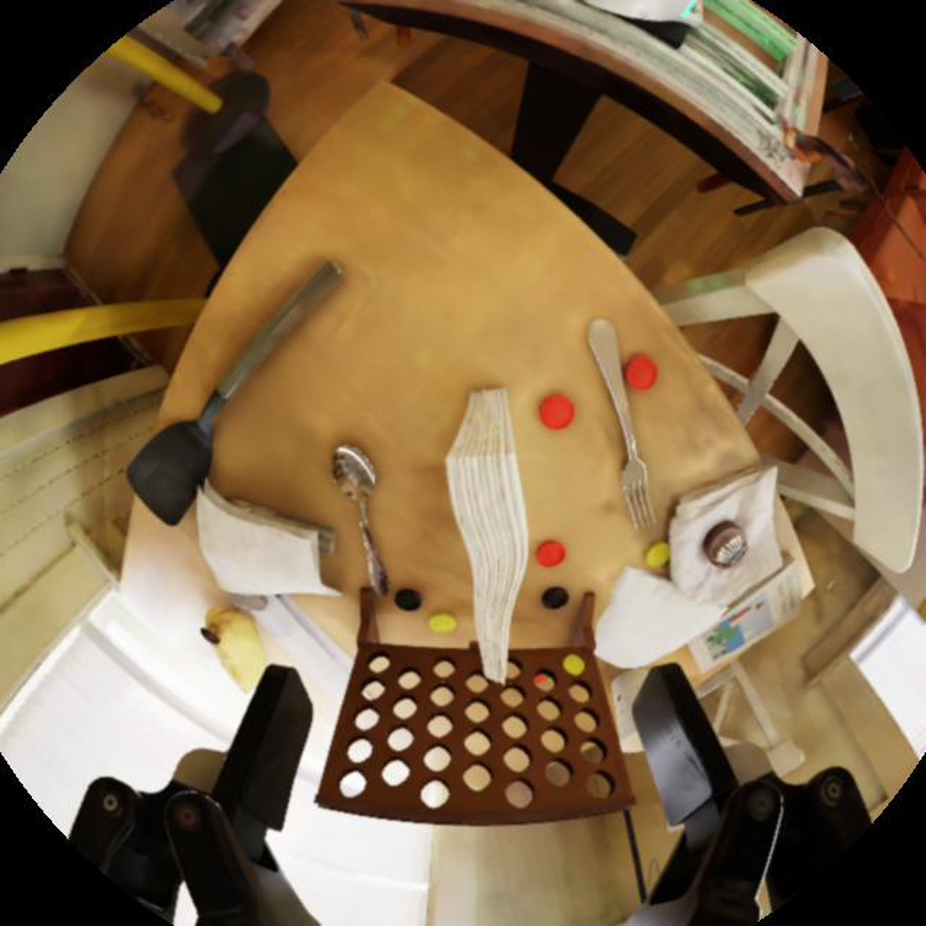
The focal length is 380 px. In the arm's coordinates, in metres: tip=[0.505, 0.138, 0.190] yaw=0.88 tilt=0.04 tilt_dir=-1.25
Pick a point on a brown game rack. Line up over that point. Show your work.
Brown game rack: pixel (489, 802)
Going straight down, the gripper lands at: (473, 499)
Error right in the image ≈ 0.018 m
Error up in the image ≈ -0.251 m
Image right, in the arm's axes = (cos(yaw), sin(yaw)) = (cos(0.88), sin(0.88)) = (0.637, 0.771)
Image up, in the arm's axes = (-sin(yaw), cos(yaw)) = (-0.771, 0.637)
Move = error right × image right + error up × image up = 0.018 × (0.637, 0.771) + (-0.251) × (-0.771, 0.637) = (0.205, -0.146) m
Target = tip + move = (0.505, 0.138) + (0.205, -0.146) = (0.710, -0.008) m
Length of the move = √(0.205² + (-0.146)²) = 0.252 m
Lined up before moving (within 0.02 m)? 0.252 ≥ 0.02, so no
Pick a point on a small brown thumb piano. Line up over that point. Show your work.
Small brown thumb piano: pixel (728, 550)
Going straight down, the gripper lands at: (473, 499)
Error right in the image ≈ 0.294 m
Error up in the image ≈ -0.141 m
Image right, in the arm's axes = (cos(yaw), sin(yaw)) = (cos(0.88), sin(0.88)) = (0.637, 0.771)
Image up, in the arm's axes = (-sin(yaw), cos(yaw)) = (-0.771, 0.637)
Move = error right × image right + error up × image up = 0.294 × (0.637, 0.771) + (-0.141) × (-0.771, 0.637) = (0.296, 0.137) m
Target = tip + move = (0.505, 0.138) + (0.296, 0.137) = (0.801, 0.275) m
Length of the move = √(0.296² + 0.137²) = 0.326 m
Lined up before moving (within 0.02 m)? 0.326 ≥ 0.02, so no
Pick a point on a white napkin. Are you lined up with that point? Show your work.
White napkin: pixel (239, 541)
Going straight down, the gripper lands at: (473, 499)
Error right in the image ≈ -0.231 m
Error up in the image ≈ -0.114 m
Image right, in the arm's axes = (cos(yaw), sin(yaw)) = (cos(0.88), sin(0.88)) = (0.637, 0.771)
Image up, in the arm's axes = (-sin(yaw), cos(yaw)) = (-0.771, 0.637)
Move = error right × image right + error up × image up = -0.231 × (0.637, 0.771) + (-0.114) × (-0.771, 0.637) = (-0.059, -0.251) m
Target = tip + move = (0.505, 0.138) + (-0.059, -0.251) = (0.446, -0.113) m
Length of the move = √((-0.059)² + (-0.251)²) = 0.258 m
Lined up (within 0.02 m)? 0.258 ≥ 0.02, so no
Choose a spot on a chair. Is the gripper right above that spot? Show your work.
Chair: pixel (881, 421)
Going straight down, the gripper lands at: (473, 499)
Error right in the image ≈ 0.378 m
Error up in the image ≈ 0.047 m
Image right, in the arm's axes = (cos(yaw), sin(yaw)) = (cos(0.88), sin(0.88)) = (0.637, 0.771)
Image up, in the arm's axes = (-sin(yaw), cos(yaw)) = (-0.771, 0.637)
Move = error right × image right + error up × image up = 0.378 × (0.637, 0.771) + 0.047 × (-0.771, 0.637) = (0.205, 0.321) m
Target = tip + move = (0.505, 0.138) + (0.205, 0.321) = (0.710, 0.459) m
Length of the move = √(0.205² + 0.321²) = 0.381 m
Lined up (within 0.02 m)? 0.381 ≥ 0.02, so no
